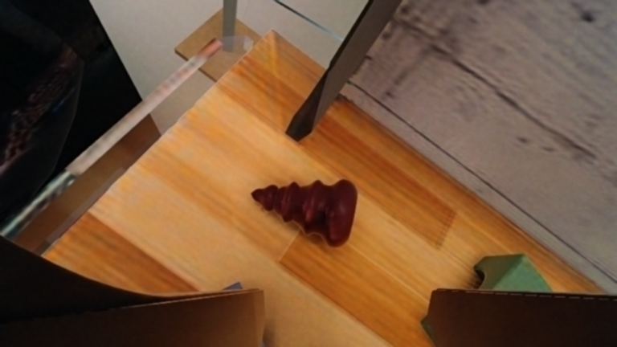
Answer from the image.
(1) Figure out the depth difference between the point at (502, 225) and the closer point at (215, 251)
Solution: ~4.9 cm.
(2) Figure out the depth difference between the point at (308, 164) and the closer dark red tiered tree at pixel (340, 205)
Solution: ~3.9 cm.
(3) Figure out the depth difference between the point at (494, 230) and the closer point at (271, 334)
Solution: ~5.0 cm.
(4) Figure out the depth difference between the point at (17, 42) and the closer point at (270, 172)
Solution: ~3.6 cm.
